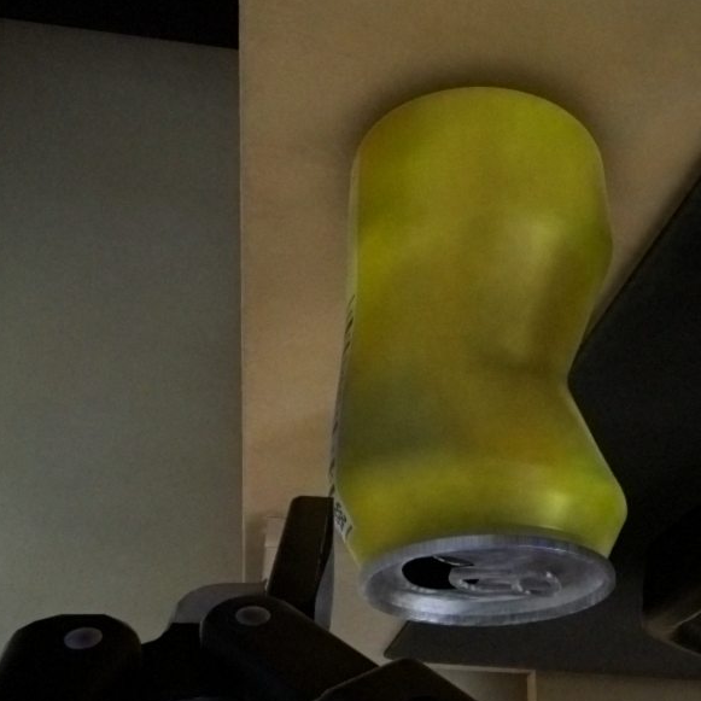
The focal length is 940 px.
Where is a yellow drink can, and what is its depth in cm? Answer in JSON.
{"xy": [463, 355], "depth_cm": 19.4}
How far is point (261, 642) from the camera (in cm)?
10.5
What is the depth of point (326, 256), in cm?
29.6
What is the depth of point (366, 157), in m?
0.233
